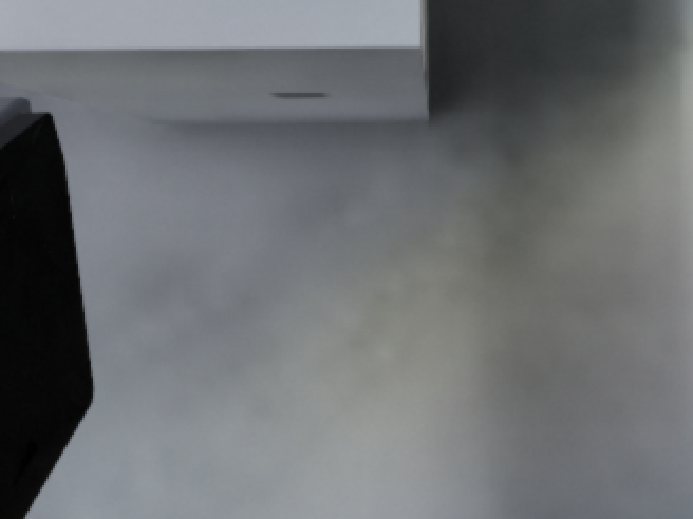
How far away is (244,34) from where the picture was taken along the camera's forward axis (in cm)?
8.8

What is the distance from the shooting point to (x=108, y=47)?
0.089 m

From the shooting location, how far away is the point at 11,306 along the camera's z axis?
70mm

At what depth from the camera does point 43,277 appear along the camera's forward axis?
0.247ft

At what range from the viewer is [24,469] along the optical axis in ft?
0.233

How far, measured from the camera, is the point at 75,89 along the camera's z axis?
0.391 feet

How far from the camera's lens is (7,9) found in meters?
0.089

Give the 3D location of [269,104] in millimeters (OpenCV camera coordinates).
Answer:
(-10, -20, 137)

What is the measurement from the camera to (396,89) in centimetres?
11.9

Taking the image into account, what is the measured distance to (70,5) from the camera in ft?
0.292
